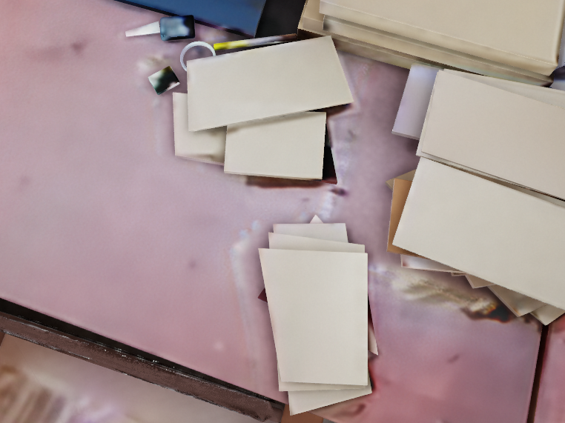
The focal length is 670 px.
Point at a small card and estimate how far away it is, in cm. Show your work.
Location: (304, 63)
Endpoints: (187, 96), (342, 68)
Size in pixels = sqrt((342 - 187)^2 + (96 - 68)^2) = 158 px
Real size ≈ 15.7 cm
Depth = focal length * real size / size in pixels = 670 * 15.7 / 158 = 66.6 cm
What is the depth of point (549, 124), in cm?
58.0
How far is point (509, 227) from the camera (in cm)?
55.7
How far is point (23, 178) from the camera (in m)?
0.68
